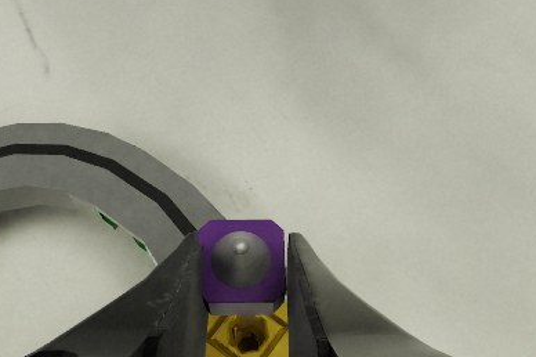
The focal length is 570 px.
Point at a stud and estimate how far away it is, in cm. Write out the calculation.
Location: (236, 249)
Opposite edges: (240, 220), (243, 315)
Span in the image = sqrt((243 - 240)^2 + (315 - 220)^2) = 95 px
Real span ≈ 2.3 cm
Depth = focal length * real span / span in the image = 570 * 2.3 / 95 = 13.8 cm
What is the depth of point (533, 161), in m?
0.263
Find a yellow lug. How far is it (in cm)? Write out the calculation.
Location: (235, 335)
Opposite edges: (226, 319), (268, 351)
Span in the image = sqrt((268 - 226)^2 + (351 - 319)^2) = 53 px
Real span ≈ 1.7 cm
Depth = focal length * real span / span in the image = 570 * 1.7 / 53 = 18.3 cm
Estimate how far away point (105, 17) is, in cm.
30.2
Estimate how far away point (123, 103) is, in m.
0.278
